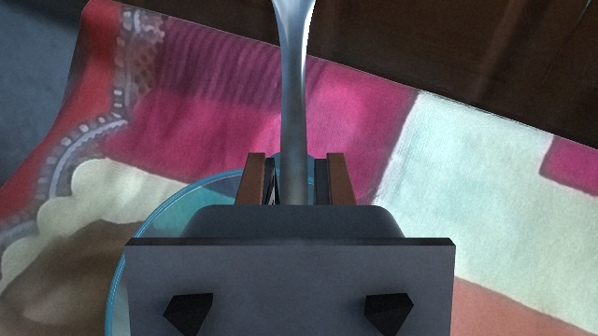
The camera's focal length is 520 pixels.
From the camera's viewpoint, the closer of the point at (x=353, y=264) and the steel fork @ (x=291, y=146) is the point at (x=353, y=264).
Depth comparison of the point at (x=139, y=256) and the point at (x=303, y=131): the farther is the point at (x=303, y=131).
The range from the camera to the point at (x=244, y=302) is 43 mm.
The z-distance from the camera to the point at (x=245, y=186) is 116 mm.
The z-distance from the camera to the point at (x=346, y=179) is 118 mm.
In this image, the depth of the point at (x=338, y=198) is roughly 113 mm.
The steel fork @ (x=291, y=146) and the point at (x=338, y=198) sit about 16 mm from each other.
The actual distance between the point at (x=244, y=302) and the point at (x=303, y=131) is close to 75 mm.
